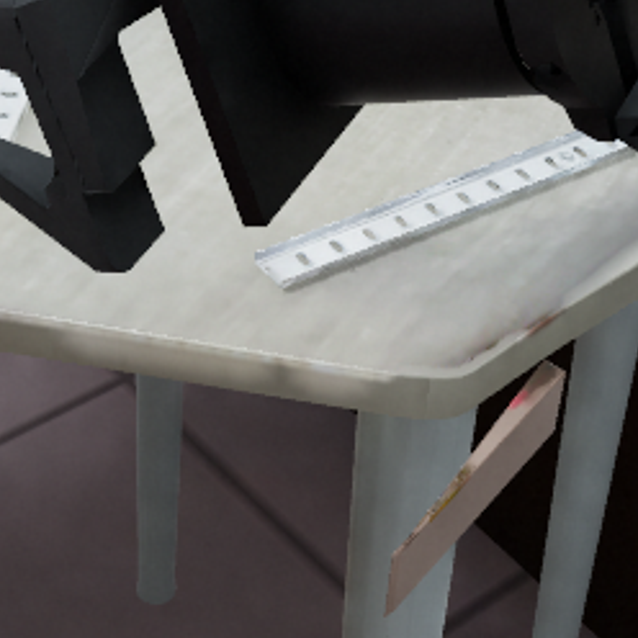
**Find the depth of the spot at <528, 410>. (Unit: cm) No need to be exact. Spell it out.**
Fifty-four centimetres

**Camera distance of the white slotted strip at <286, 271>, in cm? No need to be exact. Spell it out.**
Fifty-five centimetres

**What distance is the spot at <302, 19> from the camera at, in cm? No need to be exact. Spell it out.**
Thirty-six centimetres

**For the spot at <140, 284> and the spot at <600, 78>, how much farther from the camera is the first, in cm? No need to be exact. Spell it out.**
Nineteen centimetres

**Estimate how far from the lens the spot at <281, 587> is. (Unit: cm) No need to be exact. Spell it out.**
One hundred sixty-seven centimetres

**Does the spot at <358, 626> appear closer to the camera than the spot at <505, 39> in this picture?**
No

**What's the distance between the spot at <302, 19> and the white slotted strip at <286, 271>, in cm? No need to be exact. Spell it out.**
Twenty centimetres

